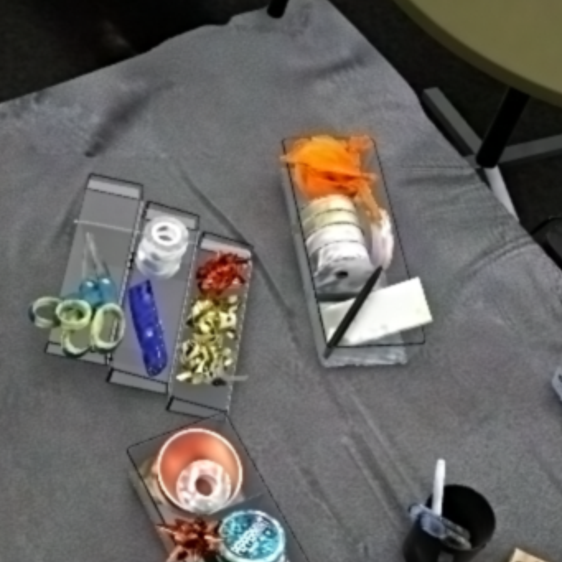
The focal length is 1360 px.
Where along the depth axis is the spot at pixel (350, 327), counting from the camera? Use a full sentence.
The distance from the camera to the spot at pixel (350, 327) comes out to 173 cm.
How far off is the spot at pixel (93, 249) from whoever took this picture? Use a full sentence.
The distance from the camera to the spot at pixel (93, 249) comes out to 164 cm.
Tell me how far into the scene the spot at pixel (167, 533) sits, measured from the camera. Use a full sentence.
The spot at pixel (167, 533) is at a depth of 147 cm.
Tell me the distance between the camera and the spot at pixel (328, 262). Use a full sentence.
The spot at pixel (328, 262) has a depth from the camera of 172 cm.
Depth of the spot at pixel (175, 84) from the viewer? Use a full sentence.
The distance from the camera to the spot at pixel (175, 84) comes out to 194 cm.
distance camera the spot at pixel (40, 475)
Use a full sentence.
In this image, the depth of the spot at pixel (40, 475) is roughly 156 cm.
